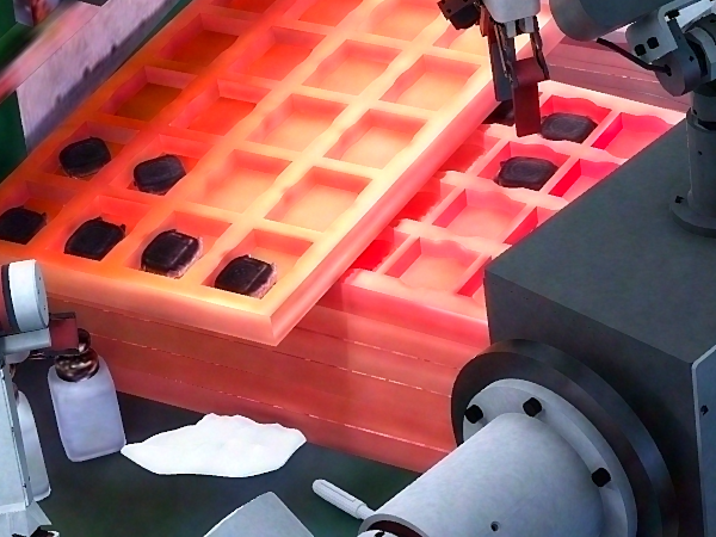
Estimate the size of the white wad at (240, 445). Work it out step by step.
True size ≈ 13.3 cm
Opposite edges: (144, 441), (297, 448)
Apparent size = √((297 − 144)² + (448 − 441)²) = 153 px
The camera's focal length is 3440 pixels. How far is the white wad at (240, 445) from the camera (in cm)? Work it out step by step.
Depth = focal length × true size ÷ apparent size = 3440 × 13.3 ÷ 153 = 299.0 cm
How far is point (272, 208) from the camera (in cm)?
285.2
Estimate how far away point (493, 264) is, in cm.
208.8
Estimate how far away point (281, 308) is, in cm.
273.7
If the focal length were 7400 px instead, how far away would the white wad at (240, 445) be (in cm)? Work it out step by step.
Depth = focal length × true size ÷ apparent size = 7400 × 13.3 ÷ 153 = 643.3 cm
